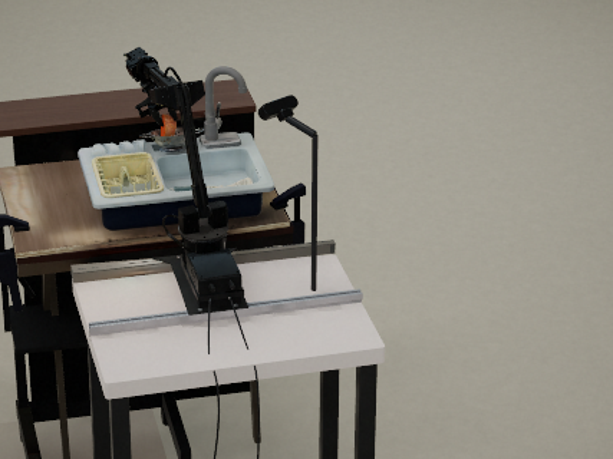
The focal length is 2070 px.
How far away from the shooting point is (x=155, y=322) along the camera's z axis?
13.562 ft

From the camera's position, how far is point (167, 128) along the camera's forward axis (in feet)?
14.825

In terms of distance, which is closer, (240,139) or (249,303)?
(249,303)

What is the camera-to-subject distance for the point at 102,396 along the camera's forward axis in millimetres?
4330

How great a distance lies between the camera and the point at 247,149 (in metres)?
4.556

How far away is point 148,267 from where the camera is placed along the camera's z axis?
170.34 inches

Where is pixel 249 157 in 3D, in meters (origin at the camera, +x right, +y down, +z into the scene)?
(-0.126, -0.159, 4.539)

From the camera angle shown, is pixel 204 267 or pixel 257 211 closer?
pixel 204 267

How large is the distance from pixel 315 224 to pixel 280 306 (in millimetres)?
180

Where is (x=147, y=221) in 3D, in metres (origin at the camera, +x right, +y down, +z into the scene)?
(-0.338, -0.017, 4.392)

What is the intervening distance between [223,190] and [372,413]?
59.0 centimetres

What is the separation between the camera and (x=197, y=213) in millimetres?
4199

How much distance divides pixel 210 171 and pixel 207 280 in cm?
50.5

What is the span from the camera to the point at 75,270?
14.107 ft

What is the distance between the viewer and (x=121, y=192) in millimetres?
4471

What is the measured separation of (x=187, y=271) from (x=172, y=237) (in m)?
0.076

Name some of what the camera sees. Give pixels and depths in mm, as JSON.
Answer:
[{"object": "yellow dish rack", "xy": [117, 171], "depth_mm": 4502}, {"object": "pale blue sink", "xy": [233, 158], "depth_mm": 4572}]
